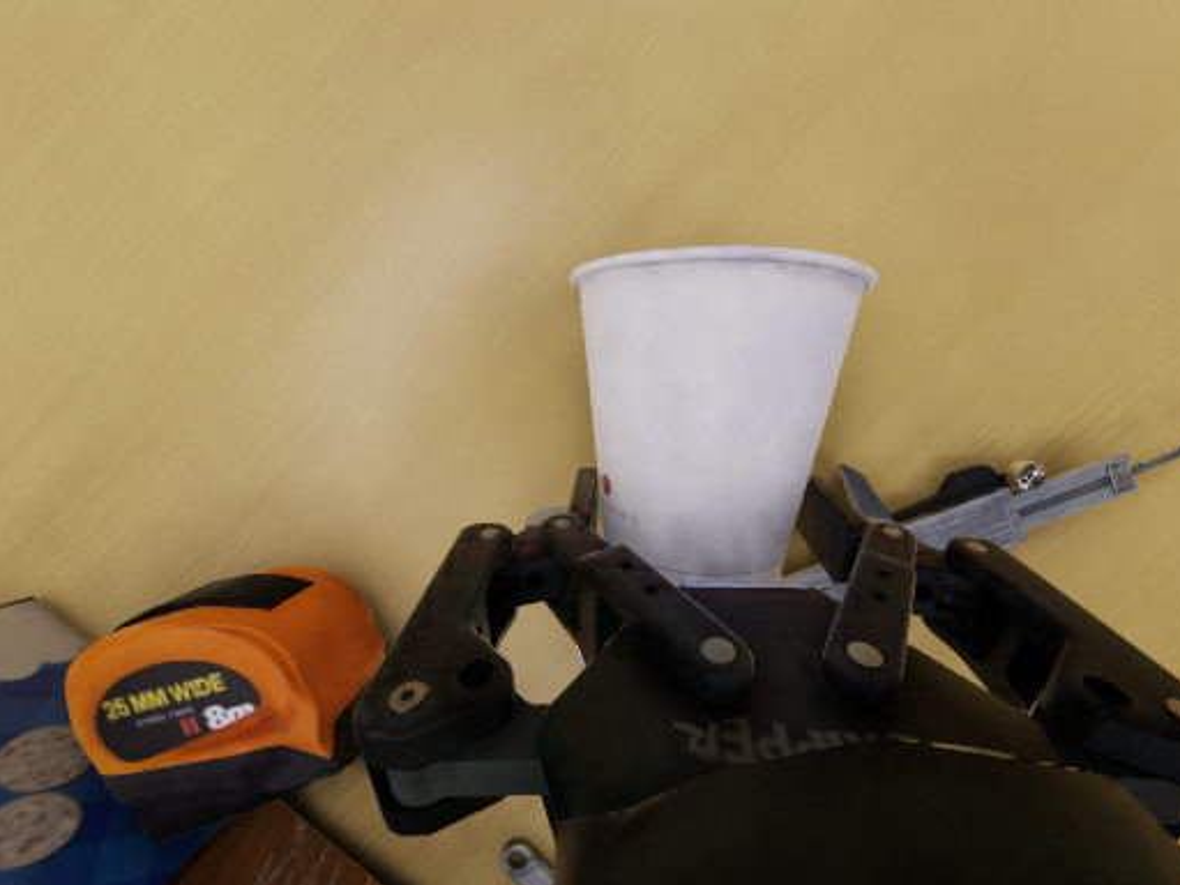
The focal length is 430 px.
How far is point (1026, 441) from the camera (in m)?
0.188
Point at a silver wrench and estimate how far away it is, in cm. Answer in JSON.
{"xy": [538, 863], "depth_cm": 19.6}
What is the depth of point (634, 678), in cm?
7.7
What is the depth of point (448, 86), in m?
0.171
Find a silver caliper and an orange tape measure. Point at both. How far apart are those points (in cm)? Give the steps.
Silver caliper: pixel (971, 510), depth ≈ 17.5 cm
Orange tape measure: pixel (206, 683), depth ≈ 13.9 cm
Offset across the image ≈ 27.9 cm
Depth offset = 17.5 − 13.9 = 3.6 cm
Straight-line distance = √(offset across the image² + depth offset²) = √(27.9² + 3.6²) = 28.1 cm
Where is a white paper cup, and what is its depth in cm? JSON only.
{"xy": [736, 383], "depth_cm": 10.9}
